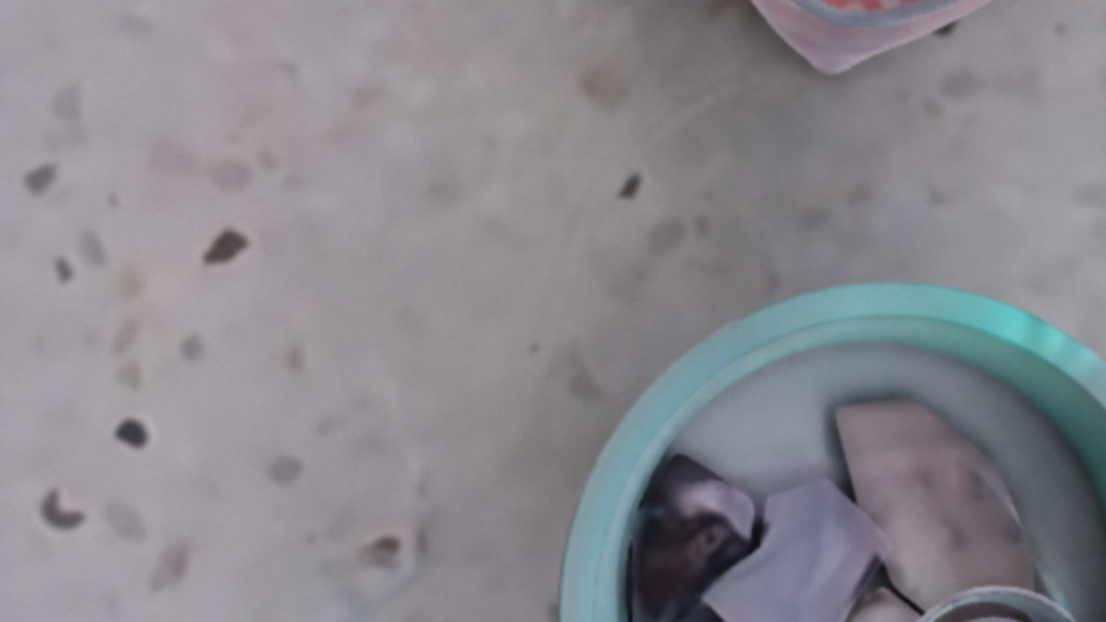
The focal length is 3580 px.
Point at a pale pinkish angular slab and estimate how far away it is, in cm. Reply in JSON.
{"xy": [963, 505], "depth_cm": 191.7}
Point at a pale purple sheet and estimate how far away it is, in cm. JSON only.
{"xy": [789, 616], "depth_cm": 190.0}
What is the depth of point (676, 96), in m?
2.112
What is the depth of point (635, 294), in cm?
210.6
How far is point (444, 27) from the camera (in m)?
2.113
